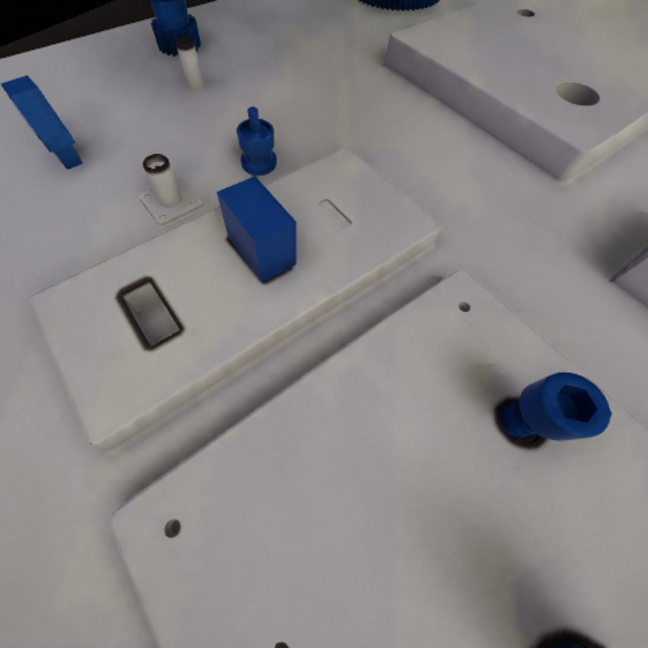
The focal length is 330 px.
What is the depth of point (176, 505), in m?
0.071
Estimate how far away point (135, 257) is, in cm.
10.1
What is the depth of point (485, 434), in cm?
7.9
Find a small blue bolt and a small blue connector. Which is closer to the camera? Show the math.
Small blue bolt: at (559, 420), depth ≈ 6.2 cm
Small blue connector: at (255, 159), depth ≈ 12.6 cm
Depths: 6.2 < 12.6
Answer: small blue bolt
